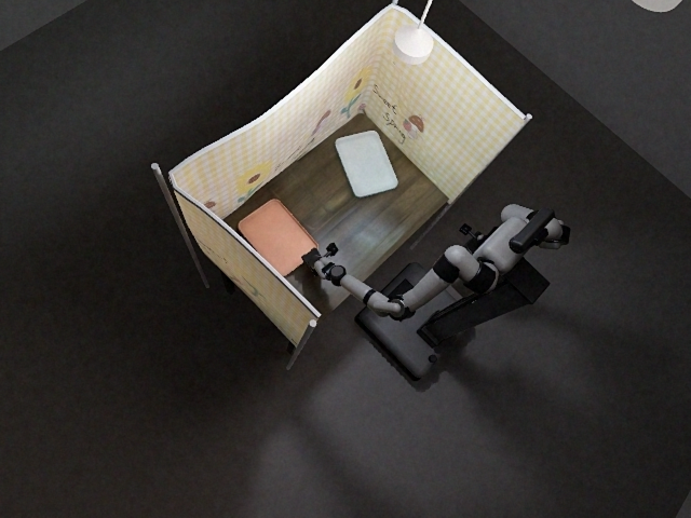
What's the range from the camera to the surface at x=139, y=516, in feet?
Measured from the camera, the surface at x=139, y=516 is 7.7 feet away.
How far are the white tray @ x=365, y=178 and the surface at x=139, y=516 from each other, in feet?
Taking depth into account, the white tray @ x=365, y=178 and the surface at x=139, y=516 are 6.3 feet apart.
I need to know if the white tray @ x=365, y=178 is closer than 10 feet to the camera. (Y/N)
Y.
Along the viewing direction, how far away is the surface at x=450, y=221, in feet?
The surface at x=450, y=221 appears at a camera distance of 10.1 feet.
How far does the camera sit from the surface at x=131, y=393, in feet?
The z-distance from the camera to the surface at x=131, y=393 is 8.2 feet.
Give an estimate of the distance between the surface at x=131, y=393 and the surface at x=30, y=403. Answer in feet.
The Euclidean distance from the surface at x=131, y=393 to the surface at x=30, y=403 measures 1.5 feet.
